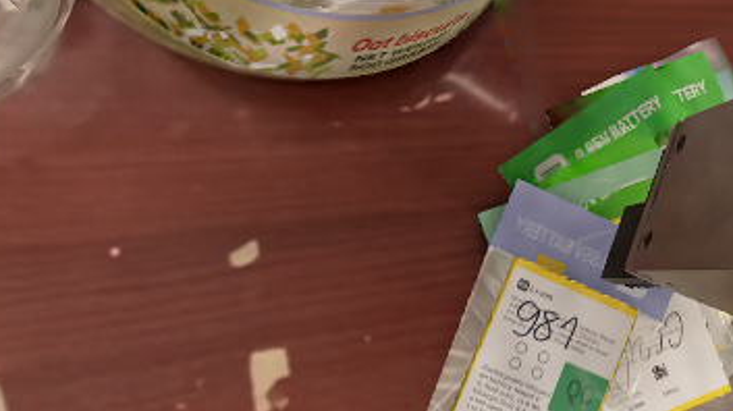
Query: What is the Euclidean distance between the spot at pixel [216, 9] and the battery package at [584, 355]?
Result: 19.5 centimetres
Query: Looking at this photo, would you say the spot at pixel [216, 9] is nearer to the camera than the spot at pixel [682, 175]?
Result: no
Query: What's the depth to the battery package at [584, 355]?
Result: 37.3 centimetres
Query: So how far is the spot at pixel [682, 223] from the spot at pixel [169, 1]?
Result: 21.4 centimetres
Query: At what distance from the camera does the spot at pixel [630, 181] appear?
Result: 39.2 centimetres
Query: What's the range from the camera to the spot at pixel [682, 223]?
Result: 21.2 centimetres
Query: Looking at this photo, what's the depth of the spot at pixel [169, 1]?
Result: 34.9 centimetres
